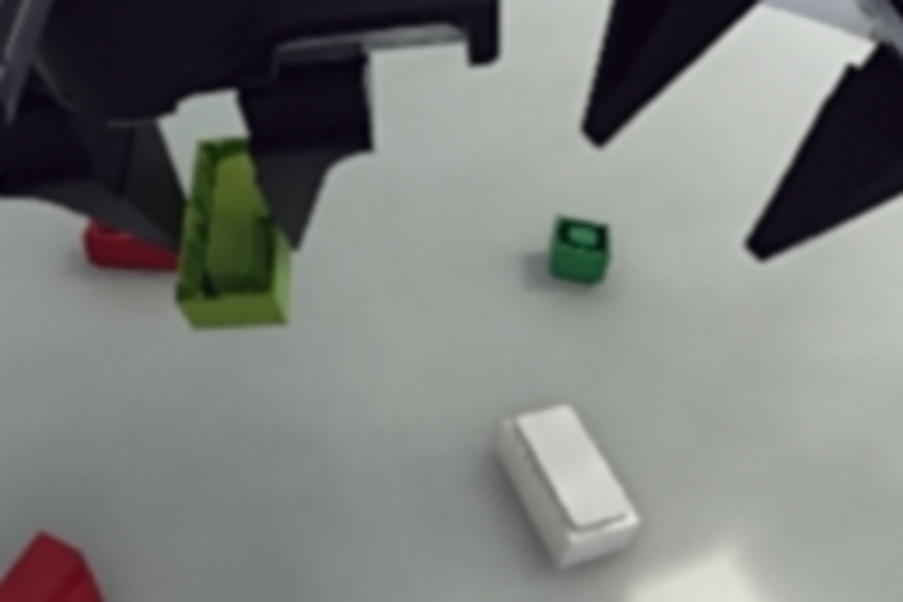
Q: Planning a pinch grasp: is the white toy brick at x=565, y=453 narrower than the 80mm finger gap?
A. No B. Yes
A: B. Yes
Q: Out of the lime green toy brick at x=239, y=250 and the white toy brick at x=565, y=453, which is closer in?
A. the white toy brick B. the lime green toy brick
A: B. the lime green toy brick
